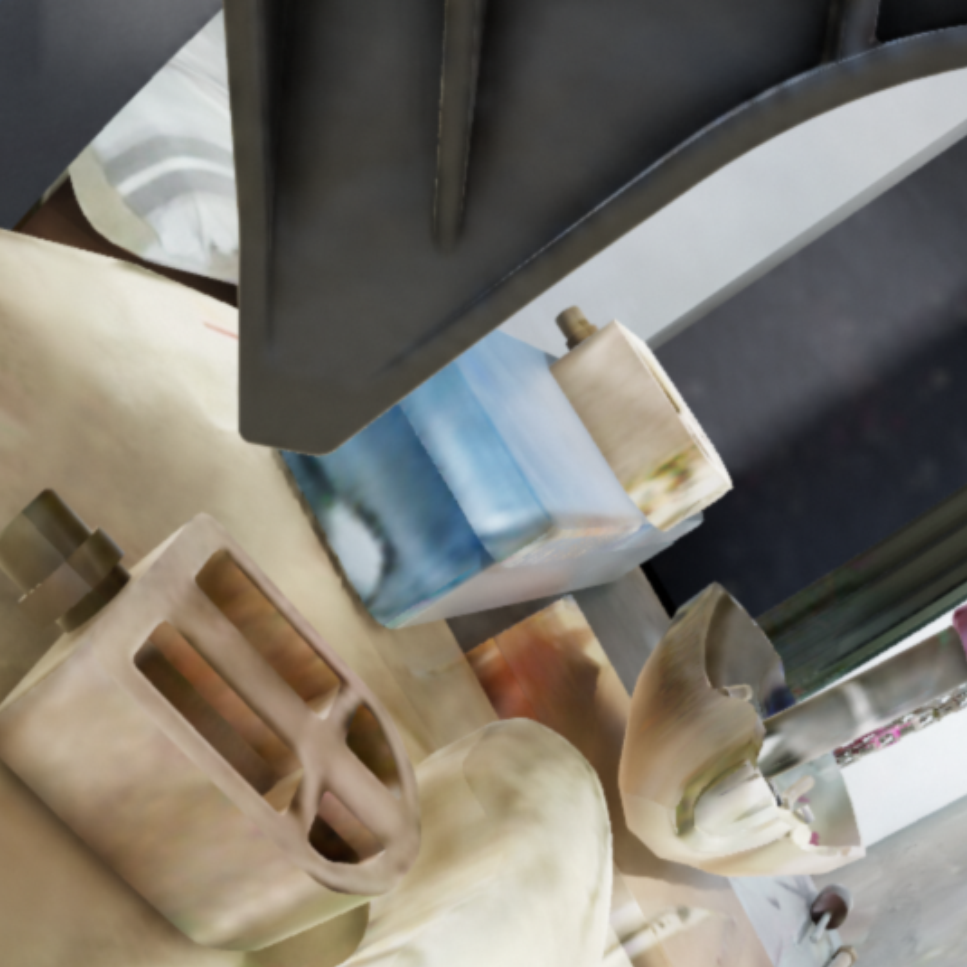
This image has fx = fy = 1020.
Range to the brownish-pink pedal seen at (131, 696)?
161 millimeters
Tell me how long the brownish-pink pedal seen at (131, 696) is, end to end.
93 millimeters
